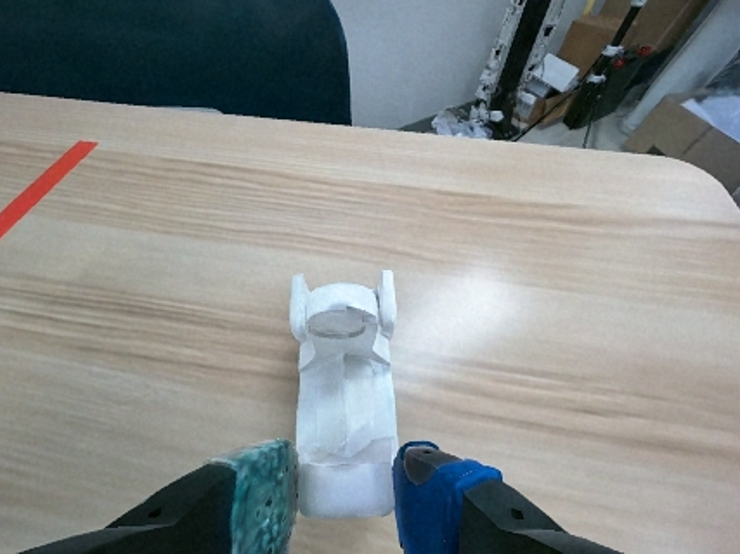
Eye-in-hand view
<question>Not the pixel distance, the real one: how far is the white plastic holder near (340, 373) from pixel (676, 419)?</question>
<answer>roughly 174 mm</answer>
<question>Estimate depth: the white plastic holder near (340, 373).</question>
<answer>roughly 110 mm</answer>
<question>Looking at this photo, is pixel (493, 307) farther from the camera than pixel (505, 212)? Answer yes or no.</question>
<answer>no</answer>
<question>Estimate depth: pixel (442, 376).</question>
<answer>roughly 166 mm</answer>
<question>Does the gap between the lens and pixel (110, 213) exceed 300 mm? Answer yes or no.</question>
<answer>no</answer>
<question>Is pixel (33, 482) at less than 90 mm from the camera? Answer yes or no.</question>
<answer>no</answer>
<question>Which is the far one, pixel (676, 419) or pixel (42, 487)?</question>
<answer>pixel (676, 419)</answer>
